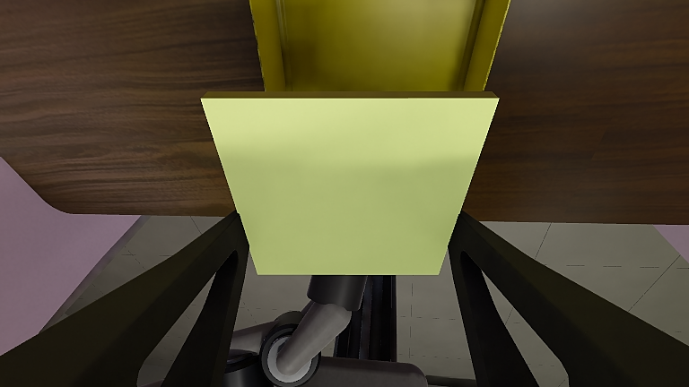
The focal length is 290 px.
Q1. Using depth, how far is point column 449, row 203 from point column 79, row 45, in inches? A rough figure will do. Spell it out.
A1. Sixteen inches

Q2. I'd like the distance from the camera to point column 164, row 190. Answer in inches. A rough figure will do. Spell it out.
A2. Seventeen inches

Q3. Which one is more distant from the lens: point column 449, row 203 or point column 346, row 76?
A3. Point column 346, row 76

Q4. camera distance: point column 48, row 217 less than point column 213, row 125? Return a boolean.
A4. False

Q5. Compared with point column 150, row 210, is point column 79, row 45 farther from the camera? Return a boolean.
A5. False

Q6. Compute the norm of the vector from point column 213, row 125 to point column 48, row 217. Answer in inches. A rough figure will do. Spell it out.
A6. Twenty-five inches

